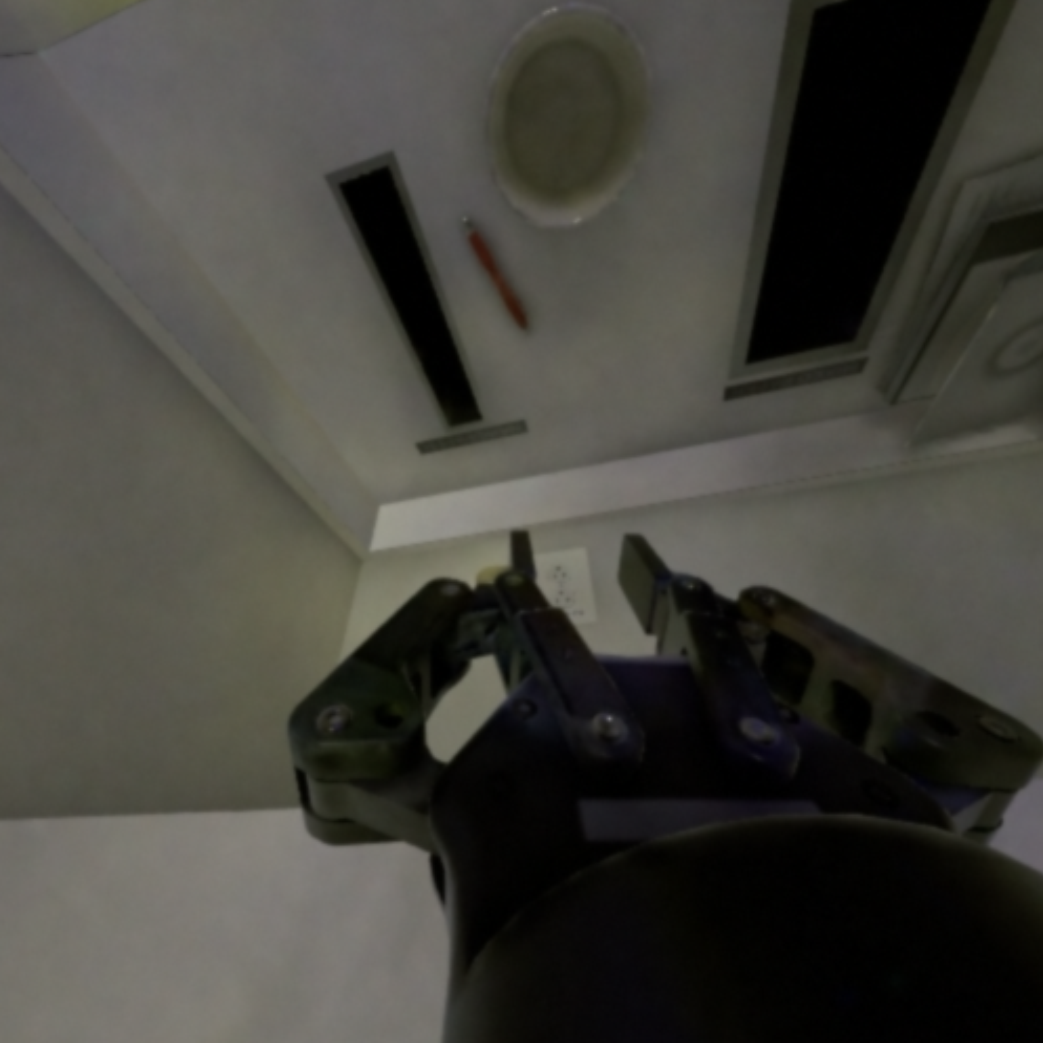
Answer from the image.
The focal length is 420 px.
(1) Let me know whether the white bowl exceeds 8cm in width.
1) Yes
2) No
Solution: 1)
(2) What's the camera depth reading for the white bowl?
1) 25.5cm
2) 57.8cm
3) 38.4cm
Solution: 3)
